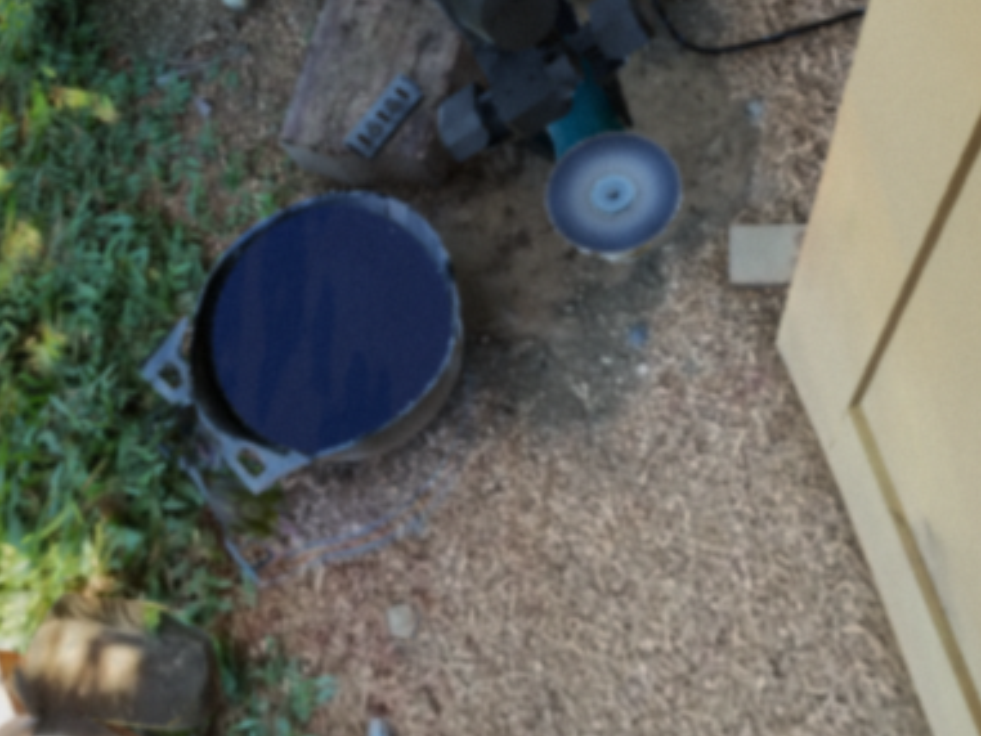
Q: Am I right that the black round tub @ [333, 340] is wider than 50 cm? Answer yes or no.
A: no
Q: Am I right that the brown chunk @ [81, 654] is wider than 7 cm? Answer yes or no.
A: yes
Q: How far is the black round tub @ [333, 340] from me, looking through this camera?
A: Around 121.7 cm.
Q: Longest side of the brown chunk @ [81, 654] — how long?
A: Probably 16.3 cm.
